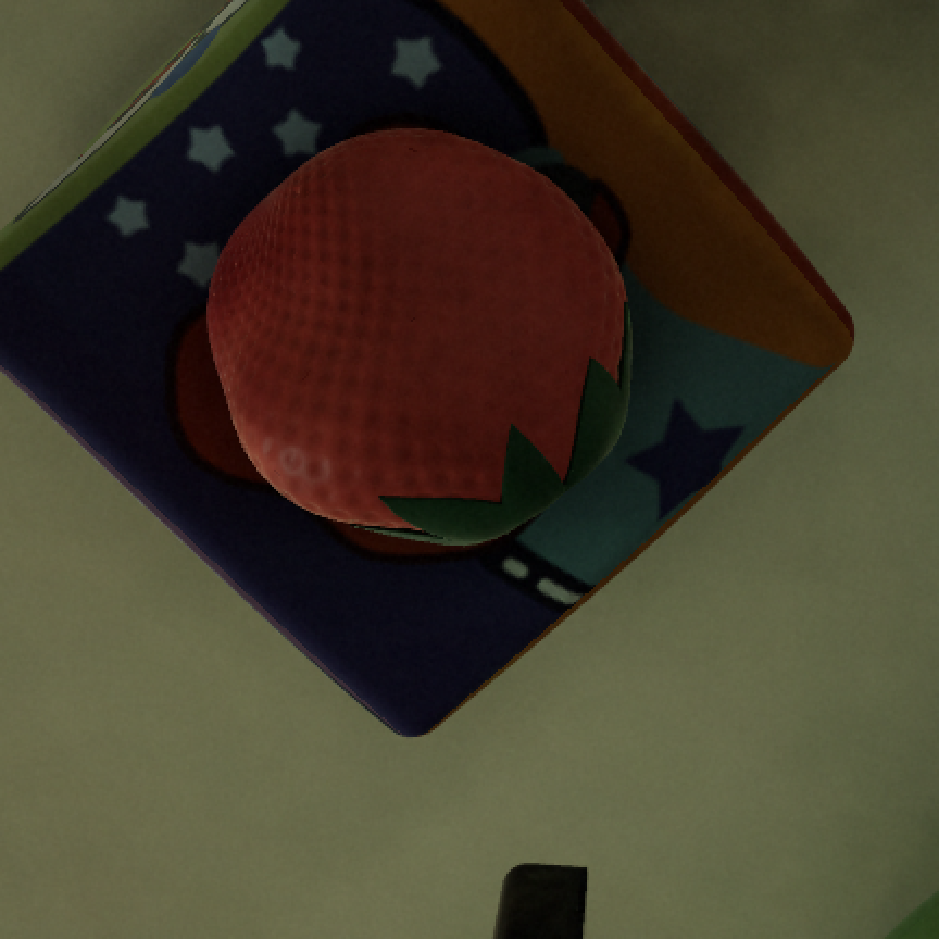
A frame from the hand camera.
Sideways distance, fingertips to the red fruit located at [442, 346]? Reply in plain English. Answer: Something like 4.9 centimeters to the left.
In the gripper's frame of reference, is the red fruit located at [442, 346] up or down from the jaws' axis, and how much? Reply in plain English. Answer: 5.4 centimeters up in the wrist view.
How far the fingers are from the surface at [246, 51]? Reply in plain English. Answer: Looks like 12.6 centimeters.
would 6 centimeters of forward travel leave the gripper short of the red fruit located at [442, 346] Answer: no
how far in front of the tool tip is the surface at [177, 309], along the approach
Reply in plain English. Answer: Still 6.0 centimeters.
If the end effector should aim straight at the surface at [177, 309], what in-plane move is needed? Reply in plain English. Answer: 8.3 centimeters to the left and 5.4 centimeters up in the gripper's own frame.
